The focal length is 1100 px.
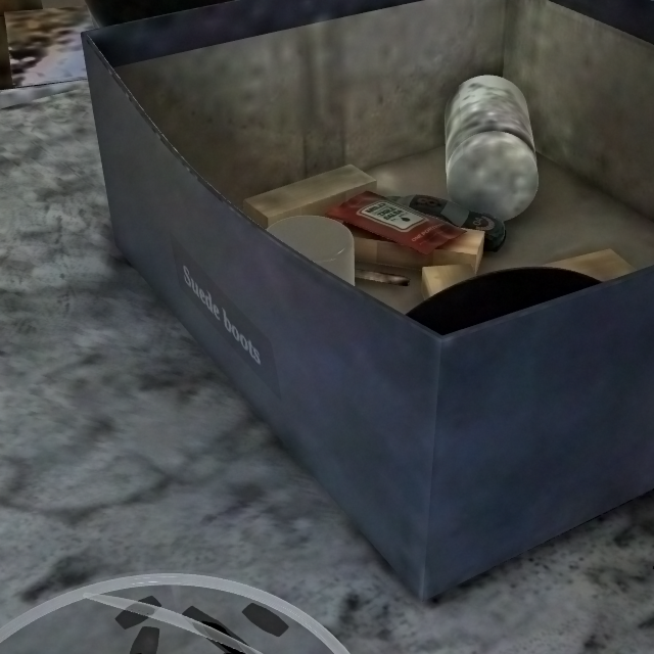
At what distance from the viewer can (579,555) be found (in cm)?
42.1

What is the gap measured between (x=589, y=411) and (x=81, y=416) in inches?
8.80

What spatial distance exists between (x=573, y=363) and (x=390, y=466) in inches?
2.83

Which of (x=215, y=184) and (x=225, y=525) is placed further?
(x=215, y=184)

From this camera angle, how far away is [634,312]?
368 millimetres

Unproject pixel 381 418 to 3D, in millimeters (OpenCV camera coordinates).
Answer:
(19, 31, 376)

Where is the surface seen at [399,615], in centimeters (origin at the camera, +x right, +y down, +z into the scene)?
(2.6, 10.4, 39.7)

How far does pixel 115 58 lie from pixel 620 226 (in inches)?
11.29

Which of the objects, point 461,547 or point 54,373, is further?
point 54,373

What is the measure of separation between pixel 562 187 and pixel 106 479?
1.101 ft

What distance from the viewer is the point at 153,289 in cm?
56.6

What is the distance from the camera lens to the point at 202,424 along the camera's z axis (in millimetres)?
483

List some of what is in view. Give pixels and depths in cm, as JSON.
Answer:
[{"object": "whitish bottle", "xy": [469, 100], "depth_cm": 64.0}, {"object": "red packet", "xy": [417, 235], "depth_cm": 56.5}]

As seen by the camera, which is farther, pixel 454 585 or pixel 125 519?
pixel 125 519

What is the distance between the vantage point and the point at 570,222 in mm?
618

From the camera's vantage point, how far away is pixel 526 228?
61.2 cm

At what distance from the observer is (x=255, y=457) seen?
465 mm

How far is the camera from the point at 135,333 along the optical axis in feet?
1.765
